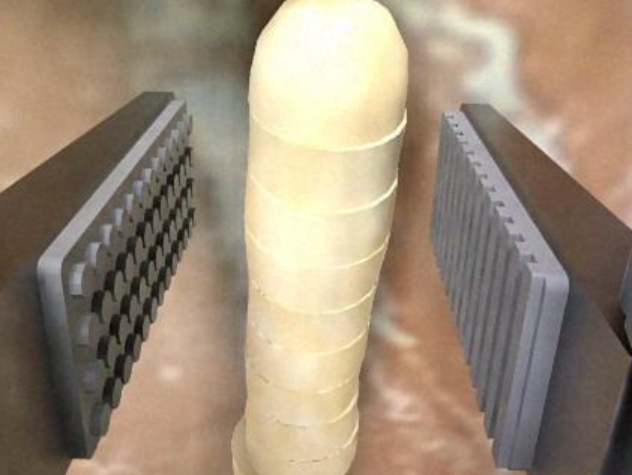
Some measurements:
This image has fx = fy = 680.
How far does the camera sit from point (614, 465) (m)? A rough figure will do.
0.05 m.
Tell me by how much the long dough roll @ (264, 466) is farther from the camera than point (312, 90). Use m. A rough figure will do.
0.06 m.
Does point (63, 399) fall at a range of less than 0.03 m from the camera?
No.
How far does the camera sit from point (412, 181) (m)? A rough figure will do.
0.13 m.
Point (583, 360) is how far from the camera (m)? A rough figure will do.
0.05 m.
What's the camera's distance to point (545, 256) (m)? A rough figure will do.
0.06 m.
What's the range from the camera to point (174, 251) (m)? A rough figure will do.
0.10 m.
